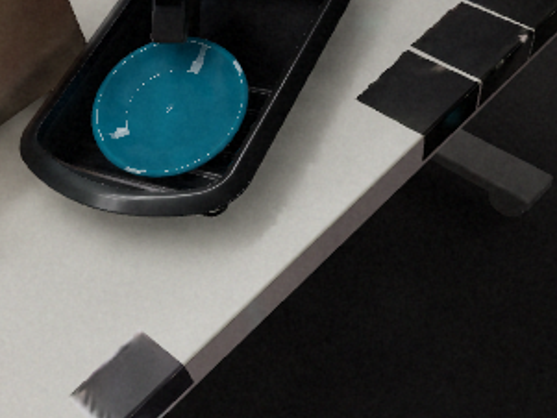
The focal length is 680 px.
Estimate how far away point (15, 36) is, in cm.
43.4
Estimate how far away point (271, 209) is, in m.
0.384
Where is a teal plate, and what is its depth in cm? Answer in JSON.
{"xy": [160, 117], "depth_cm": 42.4}
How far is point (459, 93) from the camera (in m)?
0.394
